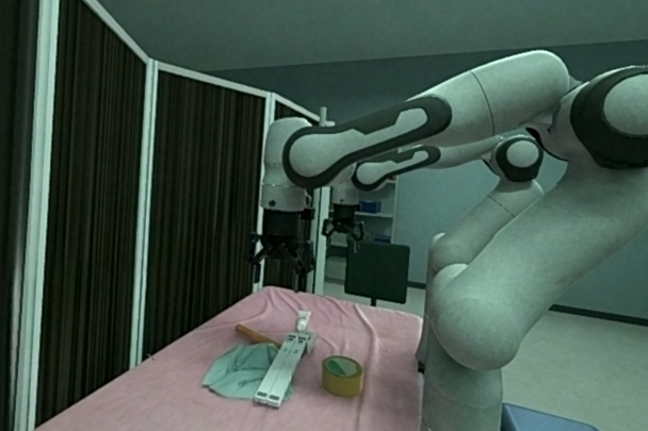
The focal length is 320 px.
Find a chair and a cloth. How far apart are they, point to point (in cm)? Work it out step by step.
Chair: pixel (388, 266), depth: about 197.3 cm
Cloth: pixel (246, 369), depth: about 83.9 cm
Offset in the image plane: about 73.0 cm
Depth offset = 197.3 - 83.9 = 113.4 cm
Straight-line distance = sqrt(offset in the image plane^2 + depth offset^2) = sqrt(73.0^2 + 113.4^2) = 134.9 cm
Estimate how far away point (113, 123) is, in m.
1.121
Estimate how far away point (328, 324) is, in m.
1.208
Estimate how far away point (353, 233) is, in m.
1.076
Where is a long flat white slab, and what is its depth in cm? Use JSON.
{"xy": [270, 390], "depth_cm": 76.8}
